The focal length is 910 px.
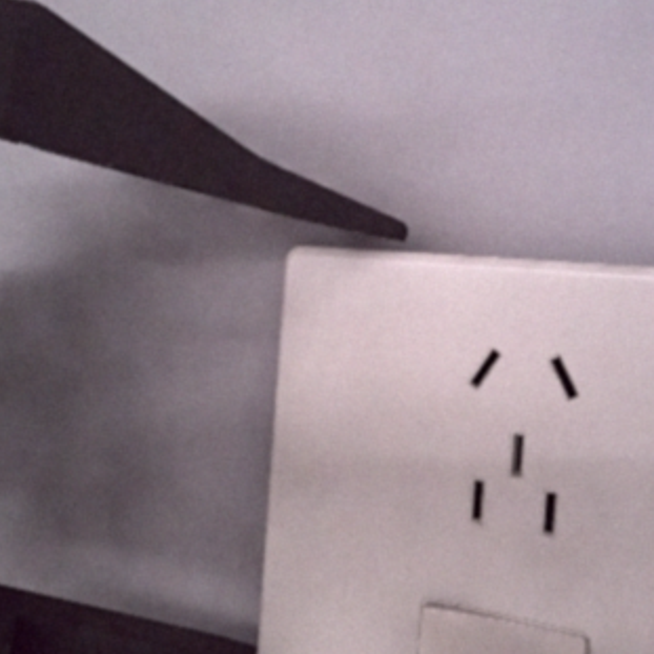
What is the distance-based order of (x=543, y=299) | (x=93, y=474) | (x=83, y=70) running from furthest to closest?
(x=93, y=474), (x=543, y=299), (x=83, y=70)

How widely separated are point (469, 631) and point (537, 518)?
0.94 inches

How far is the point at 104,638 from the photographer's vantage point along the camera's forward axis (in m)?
0.191

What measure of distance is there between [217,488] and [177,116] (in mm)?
101

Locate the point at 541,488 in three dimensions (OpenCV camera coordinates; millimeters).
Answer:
(37, 28, 158)

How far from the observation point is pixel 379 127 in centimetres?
19.5

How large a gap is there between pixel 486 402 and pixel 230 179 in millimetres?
59

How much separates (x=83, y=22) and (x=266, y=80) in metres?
0.056

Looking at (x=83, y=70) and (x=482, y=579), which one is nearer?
(x=83, y=70)

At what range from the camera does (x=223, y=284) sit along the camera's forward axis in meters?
0.212

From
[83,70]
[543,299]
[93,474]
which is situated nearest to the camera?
[83,70]

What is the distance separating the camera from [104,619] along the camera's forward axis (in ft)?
0.642

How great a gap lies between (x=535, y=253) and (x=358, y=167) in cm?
4.3

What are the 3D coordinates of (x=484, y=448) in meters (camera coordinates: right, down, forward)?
(0.028, 0.022, 0.162)

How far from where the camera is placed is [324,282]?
6.85 inches

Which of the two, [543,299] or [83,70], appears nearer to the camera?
[83,70]

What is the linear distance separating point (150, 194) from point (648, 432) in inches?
5.08

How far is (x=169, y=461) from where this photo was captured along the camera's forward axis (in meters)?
0.220

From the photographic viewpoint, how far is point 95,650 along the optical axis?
0.627 ft

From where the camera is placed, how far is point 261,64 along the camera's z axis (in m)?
0.207

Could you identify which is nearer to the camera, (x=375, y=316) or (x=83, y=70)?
(x=83, y=70)

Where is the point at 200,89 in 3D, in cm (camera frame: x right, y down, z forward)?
(-3.0, -5.6, 21.4)

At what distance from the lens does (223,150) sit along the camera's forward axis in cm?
14.8
